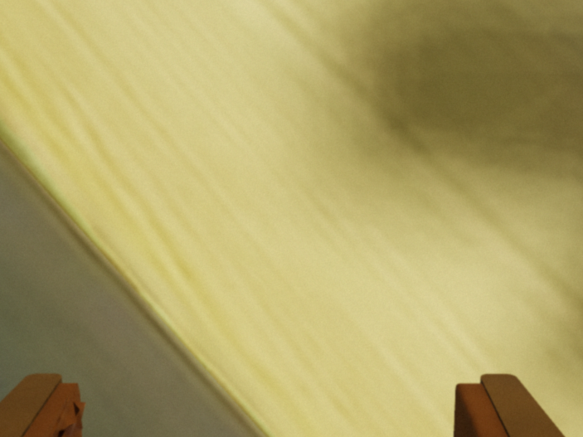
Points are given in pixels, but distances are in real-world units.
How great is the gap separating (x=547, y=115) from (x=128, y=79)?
0.11 metres

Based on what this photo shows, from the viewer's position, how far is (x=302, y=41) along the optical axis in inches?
8.09

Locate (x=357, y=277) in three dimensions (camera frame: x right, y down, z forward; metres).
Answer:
(0.016, 0.014, 0.217)

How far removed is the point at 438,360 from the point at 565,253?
0.04 meters

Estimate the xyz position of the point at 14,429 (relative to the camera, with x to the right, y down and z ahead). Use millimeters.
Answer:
(-29, 22, 93)

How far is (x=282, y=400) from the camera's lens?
9.47 inches

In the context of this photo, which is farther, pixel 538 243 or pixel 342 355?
pixel 342 355

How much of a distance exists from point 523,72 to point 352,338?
0.08 m

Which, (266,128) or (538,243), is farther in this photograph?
(266,128)

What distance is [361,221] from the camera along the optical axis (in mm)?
211

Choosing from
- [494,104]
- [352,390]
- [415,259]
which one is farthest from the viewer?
[352,390]

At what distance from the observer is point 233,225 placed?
0.761 feet

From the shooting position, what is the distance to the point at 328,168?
21.2 cm

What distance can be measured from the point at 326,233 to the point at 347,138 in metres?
0.03

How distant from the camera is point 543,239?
189mm

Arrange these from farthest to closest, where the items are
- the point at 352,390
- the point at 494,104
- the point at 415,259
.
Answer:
the point at 352,390
the point at 415,259
the point at 494,104

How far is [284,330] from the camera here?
0.765ft

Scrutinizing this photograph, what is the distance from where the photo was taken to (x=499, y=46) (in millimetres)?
182

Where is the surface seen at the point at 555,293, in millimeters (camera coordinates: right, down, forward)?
(57, 16, 191)

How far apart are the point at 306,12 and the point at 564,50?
2.32 inches

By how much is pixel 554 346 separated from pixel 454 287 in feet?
0.08

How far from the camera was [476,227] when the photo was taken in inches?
7.73

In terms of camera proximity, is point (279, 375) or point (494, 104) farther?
point (279, 375)
